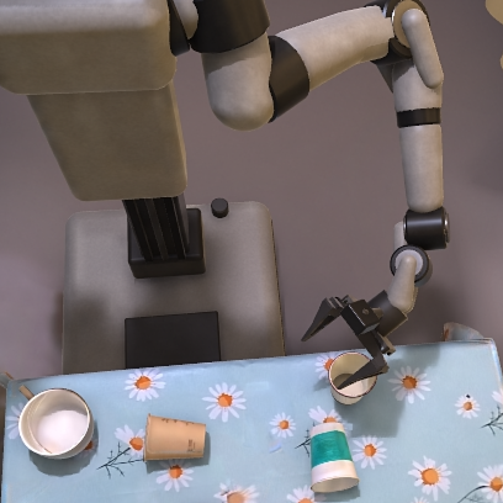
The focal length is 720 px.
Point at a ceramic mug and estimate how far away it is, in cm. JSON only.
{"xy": [44, 424], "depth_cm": 115.5}
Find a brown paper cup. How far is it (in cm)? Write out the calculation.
Location: (164, 444)
Edges: (144, 437), (204, 443)
Span in pixels = sqrt((204 - 144)**2 + (443 - 437)**2) = 60 px
True span ~ 9.1 cm
Distance = focal length * true span / span in pixels = 720 * 9.1 / 60 = 109.2 cm
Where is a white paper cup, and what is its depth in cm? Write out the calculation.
Location: (333, 449)
Edges: (335, 423), (335, 491)
Span in pixels = 491 - 423 = 68 px
True span ~ 11.2 cm
Distance = focal length * true span / span in pixels = 720 * 11.2 / 68 = 118.6 cm
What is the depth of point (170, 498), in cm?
113.4
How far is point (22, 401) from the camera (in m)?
1.171
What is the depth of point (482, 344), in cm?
128.5
